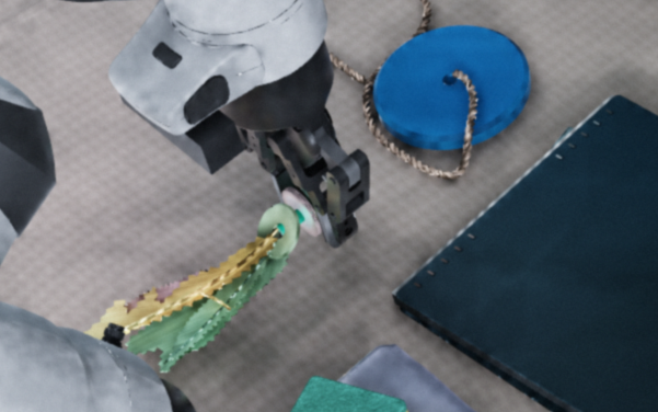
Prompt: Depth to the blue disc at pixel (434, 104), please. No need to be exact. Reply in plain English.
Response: In camera coordinates, the blue disc at pixel (434, 104) has a depth of 6 ft.

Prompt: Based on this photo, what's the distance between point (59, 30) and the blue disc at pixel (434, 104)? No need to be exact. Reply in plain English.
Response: The distance separating point (59, 30) and the blue disc at pixel (434, 104) is roughly 1 ft.

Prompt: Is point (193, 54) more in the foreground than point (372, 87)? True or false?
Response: true

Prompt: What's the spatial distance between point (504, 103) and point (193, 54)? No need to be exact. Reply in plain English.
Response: A straight line from point (504, 103) to point (193, 54) would be 1 ft long.

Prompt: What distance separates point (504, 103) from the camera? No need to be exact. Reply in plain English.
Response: From the lens, point (504, 103) is about 6 ft away.

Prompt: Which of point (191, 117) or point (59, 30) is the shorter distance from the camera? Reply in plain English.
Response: From the camera's viewpoint, the closer of point (191, 117) and point (59, 30) is point (191, 117).

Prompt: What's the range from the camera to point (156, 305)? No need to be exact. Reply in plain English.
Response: Relative to the camera, point (156, 305) sits at a depth of 6 ft.

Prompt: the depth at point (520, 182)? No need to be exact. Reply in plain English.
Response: From the viewpoint of this photo, point (520, 182) is 6 ft away.

